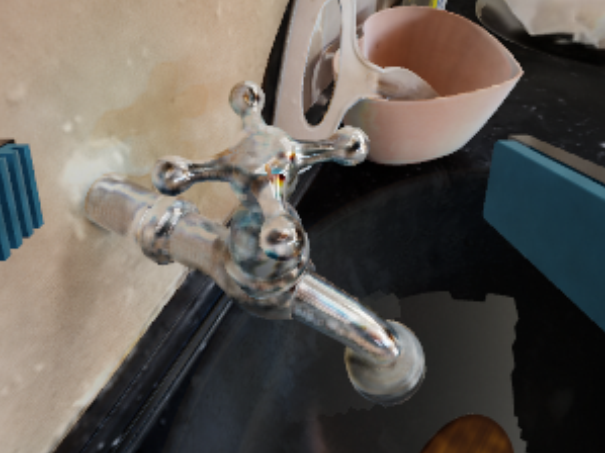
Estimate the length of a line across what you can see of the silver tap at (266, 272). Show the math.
Physical span ≈ 13.1 cm
Endpoints: (109, 171), (424, 373)
Span in pixels = sqrt((424 - 109)^2 + (373 - 171)^2) = 374 px
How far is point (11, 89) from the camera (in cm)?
13.2
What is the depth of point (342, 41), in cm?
27.3
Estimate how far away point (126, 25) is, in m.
0.162
